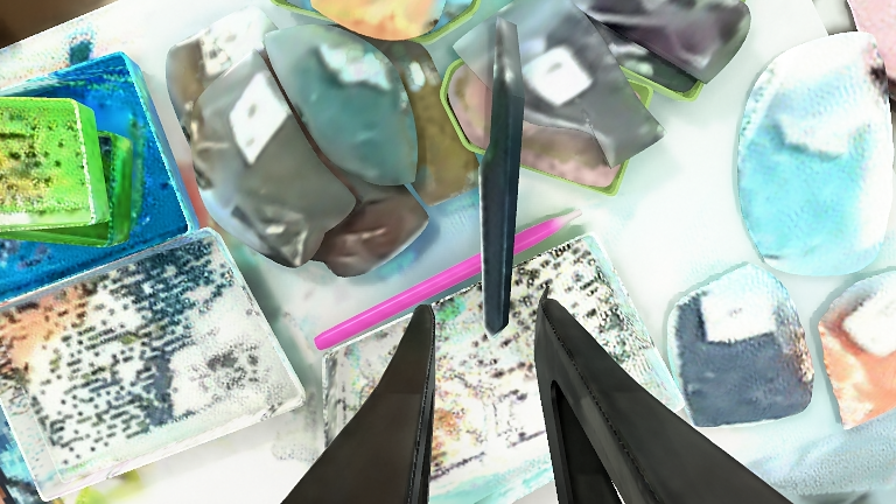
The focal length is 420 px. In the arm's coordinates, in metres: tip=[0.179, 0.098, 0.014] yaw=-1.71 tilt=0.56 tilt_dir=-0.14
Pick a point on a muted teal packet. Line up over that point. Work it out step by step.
Muted teal packet: pixel (354, 109)
Where the gripper would land: (471, 275)
Offset right in the picture: about -0.045 m
Offset up in the picture: about 0.064 m
Picture right, in the arm's axes = (cos(yaw), sin(yaw)) = (cos(-1.71), sin(-1.71)) = (-0.139, -0.990)
Picture up, in the arm's axes = (-sin(yaw), cos(yaw)) = (0.990, -0.139)
Move = offset right * picture right + offset up * picture up = -0.045 * (-0.139, -0.990) + 0.064 * (0.990, -0.139) = (0.070, 0.036) m
Goal = tip + move = (0.179, 0.098) + (0.070, 0.036) = (0.249, 0.134) m
Distance to move = sqrt(0.070^2 + 0.036^2) = 0.079 m
Lined up before moving (within 0.02 m)? 0.079 >= 0.02, so no
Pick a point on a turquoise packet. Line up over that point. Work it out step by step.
Turquoise packet: pixel (844, 175)
Where the gripper would land: (471, 275)
Offset right in the picture: about 0.148 m
Offset up in the picture: about 0.040 m
Picture right, in the arm's axes = (cos(yaw), sin(yaw)) = (cos(-1.71), sin(-1.71)) = (-0.139, -0.990)
Picture up, in the arm's axes = (-sin(yaw), cos(yaw)) = (0.990, -0.139)
Move = offset right * picture right + offset up * picture up = 0.148 * (-0.139, -0.990) + 0.040 * (0.990, -0.139) = (0.019, -0.152) m
Goal = tip + move = (0.179, 0.098) + (0.019, -0.152) = (0.198, -0.054) m
Distance to move = sqrt(0.019^2 + (-0.152)^2) = 0.153 m
Lined up before moving (within 0.02 m)? 0.153 >= 0.02, so no
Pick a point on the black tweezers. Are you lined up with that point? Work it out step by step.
Black tweezers: pixel (498, 258)
Where the gripper would land: (471, 275)
Offset right in the picture: about 0.010 m
Offset up in the picture: about 0.008 m
Picture right, in the arm's axes = (cos(yaw), sin(yaw)) = (cos(-1.71), sin(-1.71)) = (-0.139, -0.990)
Picture up, in the arm's axes = (-sin(yaw), cos(yaw)) = (0.990, -0.139)
Move = offset right * picture right + offset up * picture up = 0.010 * (-0.139, -0.990) + 0.008 * (0.990, -0.139) = (0.007, -0.011) m
Goal = tip + move = (0.179, 0.098) + (0.007, -0.011) = (0.186, 0.087) m
Distance to move = sqrt(0.007^2 + (-0.011)^2) = 0.013 m
Lined up (within 0.02 m)? 0.013 < 0.02, so yes
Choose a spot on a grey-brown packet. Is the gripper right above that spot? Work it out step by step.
Grey-brown packet: pixel (282, 224)
Where the gripper would land: (471, 275)
Offset right in the picture: about -0.075 m
Offset up in the picture: about 0.021 m
Picture right, in the arm's axes = (cos(yaw), sin(yaw)) = (cos(-1.71), sin(-1.71)) = (-0.139, -0.990)
Picture up, in the arm's axes = (-sin(yaw), cos(yaw)) = (0.990, -0.139)
Move = offset right * picture right + offset up * picture up = -0.075 * (-0.139, -0.990) + 0.021 * (0.990, -0.139) = (0.031, 0.071) m
Goal = tip + move = (0.179, 0.098) + (0.031, 0.071) = (0.210, 0.169) m
Distance to move = sqrt(0.031^2 + 0.071^2) = 0.077 m
Lined up (within 0.02 m)? 0.077 >= 0.02, so no
